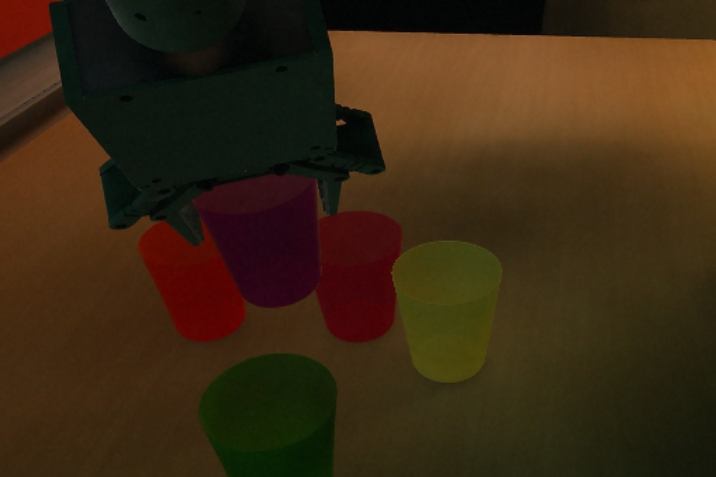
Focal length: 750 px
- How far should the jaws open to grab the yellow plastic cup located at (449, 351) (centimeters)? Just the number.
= 7
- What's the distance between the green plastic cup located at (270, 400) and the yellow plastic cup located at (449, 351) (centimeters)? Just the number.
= 13
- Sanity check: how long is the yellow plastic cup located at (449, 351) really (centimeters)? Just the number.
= 10
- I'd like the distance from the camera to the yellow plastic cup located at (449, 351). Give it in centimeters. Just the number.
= 52
